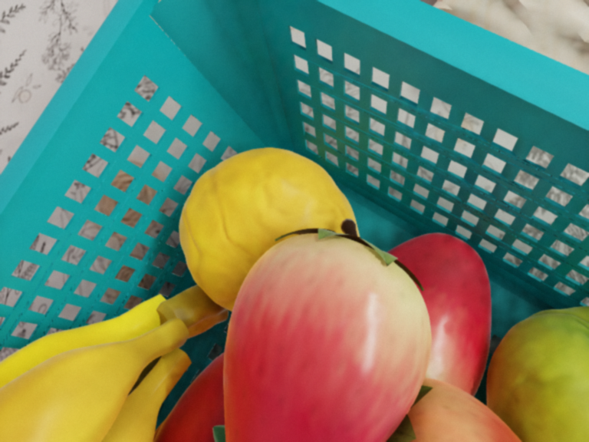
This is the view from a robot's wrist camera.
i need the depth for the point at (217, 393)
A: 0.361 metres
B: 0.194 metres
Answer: B: 0.194 metres
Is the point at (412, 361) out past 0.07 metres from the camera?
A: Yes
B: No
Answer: A: Yes
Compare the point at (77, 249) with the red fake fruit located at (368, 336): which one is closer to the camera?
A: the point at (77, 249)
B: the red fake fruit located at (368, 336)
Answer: B: the red fake fruit located at (368, 336)
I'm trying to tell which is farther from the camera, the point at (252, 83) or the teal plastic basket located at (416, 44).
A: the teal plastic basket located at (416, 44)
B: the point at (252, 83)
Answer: B: the point at (252, 83)
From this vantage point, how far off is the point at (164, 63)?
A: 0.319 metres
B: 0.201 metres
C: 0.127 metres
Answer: B: 0.201 metres
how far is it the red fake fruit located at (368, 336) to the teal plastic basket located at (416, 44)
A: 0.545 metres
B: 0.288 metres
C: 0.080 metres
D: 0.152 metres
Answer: C: 0.080 metres
